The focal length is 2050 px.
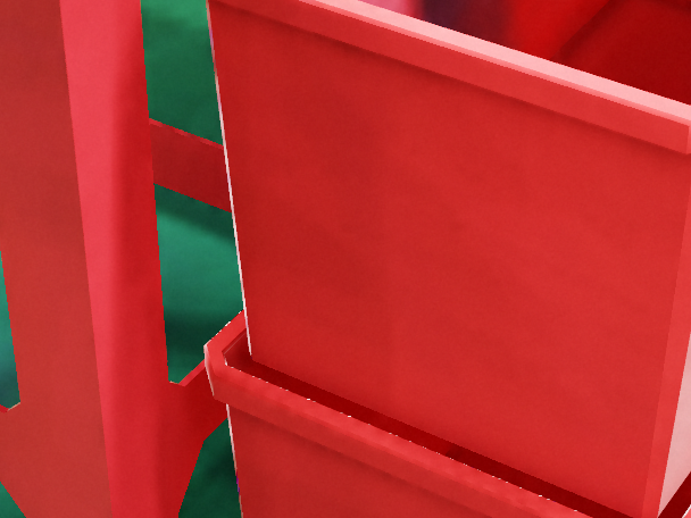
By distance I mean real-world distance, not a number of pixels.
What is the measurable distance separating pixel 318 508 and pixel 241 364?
8.1 cm

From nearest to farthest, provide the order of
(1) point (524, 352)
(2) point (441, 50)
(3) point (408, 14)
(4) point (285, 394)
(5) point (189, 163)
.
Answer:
(2) point (441, 50) < (1) point (524, 352) < (4) point (285, 394) < (3) point (408, 14) < (5) point (189, 163)

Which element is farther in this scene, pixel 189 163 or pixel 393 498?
pixel 189 163

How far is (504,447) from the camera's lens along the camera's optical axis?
92.8cm

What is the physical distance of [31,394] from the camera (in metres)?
1.00

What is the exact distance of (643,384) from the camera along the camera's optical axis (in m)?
0.86

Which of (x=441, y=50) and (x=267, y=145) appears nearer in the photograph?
(x=441, y=50)

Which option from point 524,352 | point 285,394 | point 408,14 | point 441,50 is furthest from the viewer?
point 408,14

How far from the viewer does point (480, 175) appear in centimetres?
83.8

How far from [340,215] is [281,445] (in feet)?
0.50

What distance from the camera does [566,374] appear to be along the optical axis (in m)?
0.88

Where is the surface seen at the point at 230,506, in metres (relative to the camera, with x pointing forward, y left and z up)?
(1.244, 0.070, -0.150)

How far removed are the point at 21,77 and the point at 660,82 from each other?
1.461 ft

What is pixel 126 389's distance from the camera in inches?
38.83

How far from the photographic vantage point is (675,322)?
2.716ft

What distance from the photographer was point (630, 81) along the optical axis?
46.88 inches

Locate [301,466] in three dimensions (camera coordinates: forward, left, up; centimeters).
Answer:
(100.1, 2.1, -10.1)

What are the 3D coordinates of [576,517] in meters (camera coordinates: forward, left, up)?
(0.906, -0.102, -0.114)

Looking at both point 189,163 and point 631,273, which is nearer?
point 631,273

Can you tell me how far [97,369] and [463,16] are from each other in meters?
0.28

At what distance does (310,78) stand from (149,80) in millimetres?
779

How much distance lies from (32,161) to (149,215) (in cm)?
7.1

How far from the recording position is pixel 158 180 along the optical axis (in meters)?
1.25
